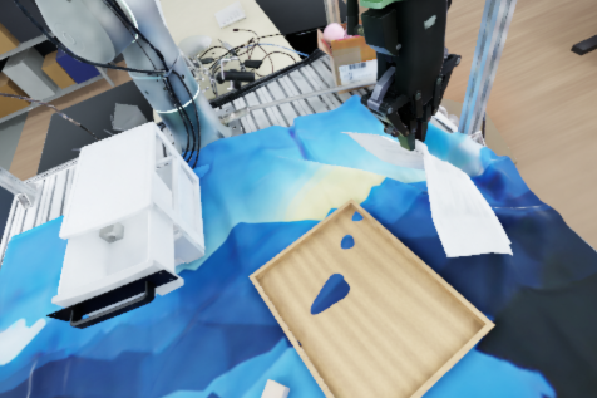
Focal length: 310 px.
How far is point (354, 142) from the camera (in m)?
0.766
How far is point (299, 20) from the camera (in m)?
1.829
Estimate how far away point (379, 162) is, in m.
0.711
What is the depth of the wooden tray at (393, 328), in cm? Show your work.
Physical size ≈ 24.4 cm
Edge pixels: (311, 360), (413, 262)
Size in the image = √((413 − 311)² + (360 − 262)²) = 141 px
Depth = focal length × physical size ÷ size in the image = 310 × 24.4 ÷ 141 = 53.6 cm
